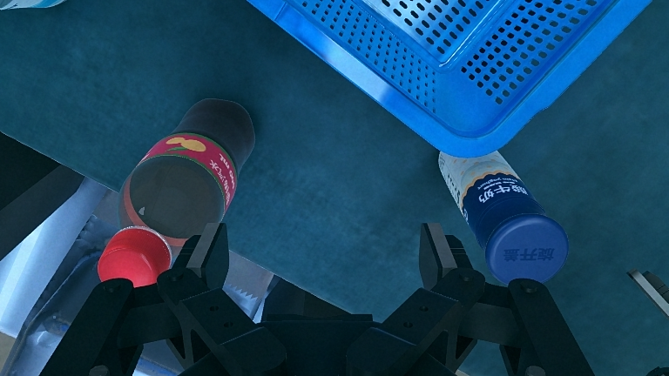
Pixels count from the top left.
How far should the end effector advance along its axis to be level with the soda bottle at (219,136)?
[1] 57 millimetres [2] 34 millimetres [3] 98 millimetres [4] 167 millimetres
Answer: [4]
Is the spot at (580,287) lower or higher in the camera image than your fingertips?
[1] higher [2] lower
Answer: [2]
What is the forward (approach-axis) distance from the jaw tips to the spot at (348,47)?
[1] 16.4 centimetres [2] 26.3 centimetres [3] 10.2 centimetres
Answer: [1]
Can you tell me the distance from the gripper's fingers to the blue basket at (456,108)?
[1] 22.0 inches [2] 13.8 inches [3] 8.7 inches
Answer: [3]
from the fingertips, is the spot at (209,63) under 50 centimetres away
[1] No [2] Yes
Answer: [2]
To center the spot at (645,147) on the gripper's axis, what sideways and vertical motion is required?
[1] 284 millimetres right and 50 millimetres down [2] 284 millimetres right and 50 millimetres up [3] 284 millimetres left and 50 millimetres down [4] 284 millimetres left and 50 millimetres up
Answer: [1]
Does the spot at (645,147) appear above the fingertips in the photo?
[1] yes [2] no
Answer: [1]
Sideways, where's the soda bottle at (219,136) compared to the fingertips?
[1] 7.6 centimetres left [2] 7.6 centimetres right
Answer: [1]
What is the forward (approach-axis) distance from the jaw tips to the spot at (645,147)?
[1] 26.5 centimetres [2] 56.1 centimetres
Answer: [1]
